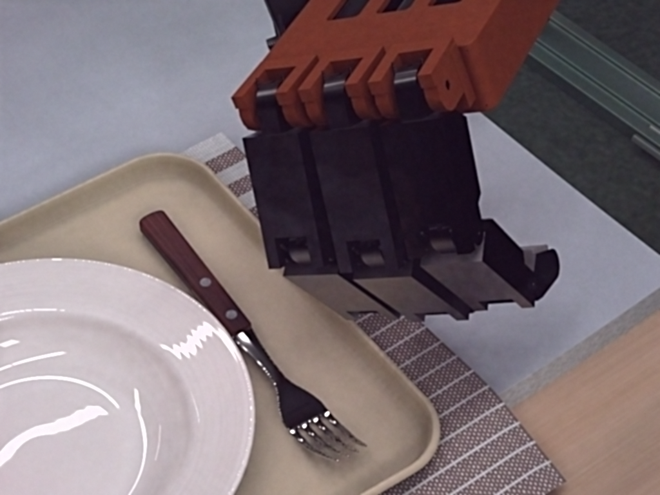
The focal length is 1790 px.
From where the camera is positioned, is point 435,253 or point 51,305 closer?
point 435,253

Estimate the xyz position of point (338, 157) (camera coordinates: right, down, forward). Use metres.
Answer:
(0.004, -0.041, 0.811)

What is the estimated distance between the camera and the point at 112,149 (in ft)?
3.432

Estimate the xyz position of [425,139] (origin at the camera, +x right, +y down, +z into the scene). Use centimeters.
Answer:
(4.2, -4.8, 78.7)

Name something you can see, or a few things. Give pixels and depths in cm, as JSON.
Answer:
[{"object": "fork", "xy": [184, 259], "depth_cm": 96.4}]

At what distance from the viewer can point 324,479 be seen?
2.892 feet

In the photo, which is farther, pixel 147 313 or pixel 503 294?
pixel 147 313

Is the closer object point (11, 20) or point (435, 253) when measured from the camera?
point (435, 253)

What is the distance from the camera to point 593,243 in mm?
999

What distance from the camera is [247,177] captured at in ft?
3.369

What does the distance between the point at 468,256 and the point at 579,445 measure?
0.171m

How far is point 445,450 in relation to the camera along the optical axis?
90.1cm

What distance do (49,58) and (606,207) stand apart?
0.950 metres

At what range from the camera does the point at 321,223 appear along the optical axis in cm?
83.2

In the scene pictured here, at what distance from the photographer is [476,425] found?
0.910 metres

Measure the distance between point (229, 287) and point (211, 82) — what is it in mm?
172

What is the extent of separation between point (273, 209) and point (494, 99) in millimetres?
115

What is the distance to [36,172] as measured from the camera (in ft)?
3.387
